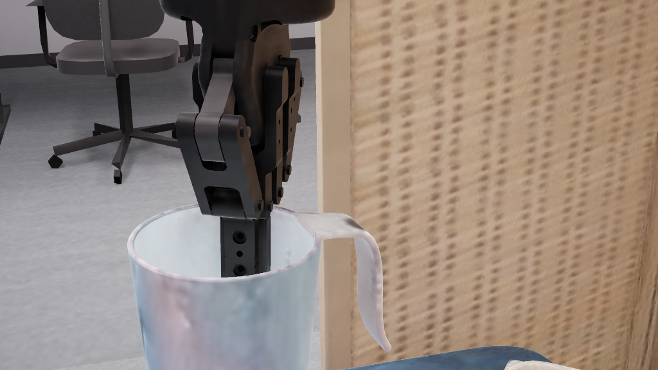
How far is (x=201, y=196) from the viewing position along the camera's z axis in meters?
0.36

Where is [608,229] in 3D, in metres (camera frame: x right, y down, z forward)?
(0.326, 0.051, 1.004)

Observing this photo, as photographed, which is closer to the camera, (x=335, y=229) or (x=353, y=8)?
(x=335, y=229)

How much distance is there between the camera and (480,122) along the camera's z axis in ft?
2.91

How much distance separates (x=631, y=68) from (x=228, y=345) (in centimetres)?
73.1

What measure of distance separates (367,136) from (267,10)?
1.668ft

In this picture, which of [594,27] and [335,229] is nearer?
[335,229]

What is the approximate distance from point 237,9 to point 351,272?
0.58m

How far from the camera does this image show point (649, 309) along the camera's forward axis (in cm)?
107.0

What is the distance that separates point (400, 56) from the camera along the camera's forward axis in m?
0.83

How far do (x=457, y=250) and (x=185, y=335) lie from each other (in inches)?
24.54

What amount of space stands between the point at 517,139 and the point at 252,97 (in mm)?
609

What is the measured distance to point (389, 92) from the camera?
83.5 centimetres

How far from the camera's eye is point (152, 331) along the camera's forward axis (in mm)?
348

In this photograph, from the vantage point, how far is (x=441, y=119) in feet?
2.84

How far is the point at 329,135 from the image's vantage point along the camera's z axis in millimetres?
819

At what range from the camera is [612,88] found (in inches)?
36.92

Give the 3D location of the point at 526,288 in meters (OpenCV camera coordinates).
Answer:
(0.226, 0.119, 0.986)

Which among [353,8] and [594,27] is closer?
[353,8]

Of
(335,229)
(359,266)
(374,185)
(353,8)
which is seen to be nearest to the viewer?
(335,229)

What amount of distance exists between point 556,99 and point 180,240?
61.6cm

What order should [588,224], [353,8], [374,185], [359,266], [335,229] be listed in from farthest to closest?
[588,224]
[374,185]
[353,8]
[359,266]
[335,229]

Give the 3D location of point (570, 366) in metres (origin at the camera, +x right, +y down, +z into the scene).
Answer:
(0.296, 0.223, 1.056)
